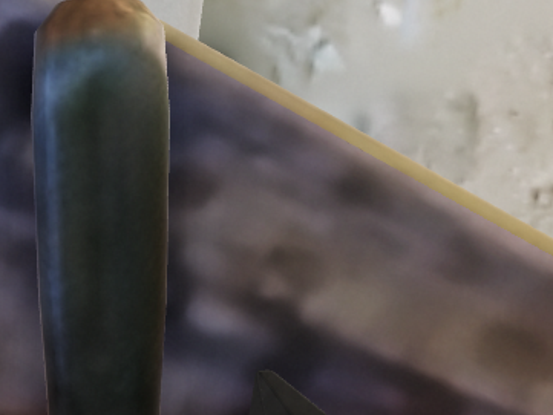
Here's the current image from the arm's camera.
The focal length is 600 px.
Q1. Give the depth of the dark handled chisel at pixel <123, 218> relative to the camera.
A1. approximately 10.9 centimetres

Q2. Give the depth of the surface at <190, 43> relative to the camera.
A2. approximately 13.6 centimetres

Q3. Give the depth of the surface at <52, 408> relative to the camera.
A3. approximately 11.5 centimetres

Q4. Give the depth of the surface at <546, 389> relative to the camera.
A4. approximately 16.4 centimetres

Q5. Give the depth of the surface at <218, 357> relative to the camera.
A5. approximately 14.1 centimetres

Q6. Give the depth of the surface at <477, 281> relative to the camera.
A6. approximately 15.8 centimetres

